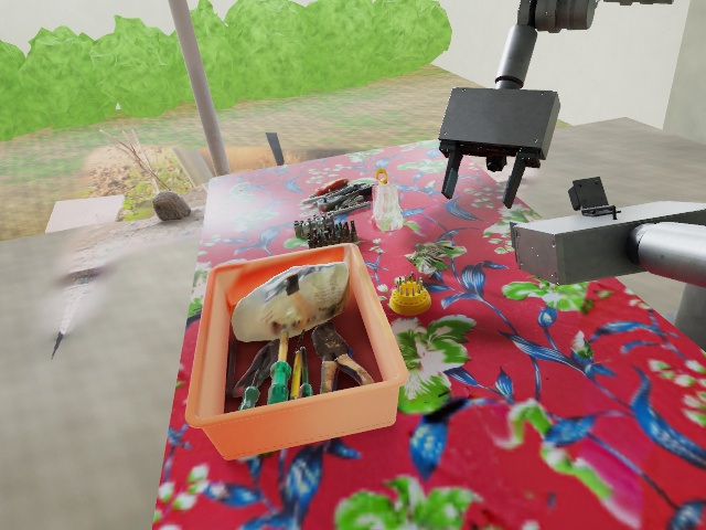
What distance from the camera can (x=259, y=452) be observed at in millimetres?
489

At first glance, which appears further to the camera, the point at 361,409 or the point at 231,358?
the point at 231,358

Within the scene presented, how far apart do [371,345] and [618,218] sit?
30.2 centimetres

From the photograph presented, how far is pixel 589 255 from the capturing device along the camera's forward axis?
0.407 m

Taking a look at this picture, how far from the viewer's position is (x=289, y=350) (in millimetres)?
610

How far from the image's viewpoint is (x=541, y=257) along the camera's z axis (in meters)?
0.434

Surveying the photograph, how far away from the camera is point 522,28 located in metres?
0.720

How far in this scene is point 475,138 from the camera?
0.717 m

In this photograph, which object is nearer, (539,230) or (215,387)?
(539,230)

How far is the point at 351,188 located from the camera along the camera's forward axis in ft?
3.362

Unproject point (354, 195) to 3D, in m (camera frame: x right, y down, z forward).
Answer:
(0.003, -0.137, 0.991)

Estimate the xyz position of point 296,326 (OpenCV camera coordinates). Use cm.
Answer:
(-7.1, 7.6, 62.3)

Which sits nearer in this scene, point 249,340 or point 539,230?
point 539,230

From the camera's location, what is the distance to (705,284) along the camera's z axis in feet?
1.084

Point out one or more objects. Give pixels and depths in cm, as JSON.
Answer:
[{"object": "rusty pliers", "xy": [333, 351], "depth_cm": 57.2}, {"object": "yellow bit holder", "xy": [404, 294], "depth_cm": 66.2}, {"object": "yellow handled screwdriver", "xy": [295, 382], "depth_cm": 54.6}]

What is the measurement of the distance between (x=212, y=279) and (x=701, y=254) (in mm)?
527

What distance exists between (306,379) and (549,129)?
18.49 inches

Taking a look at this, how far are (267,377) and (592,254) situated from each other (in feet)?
1.196
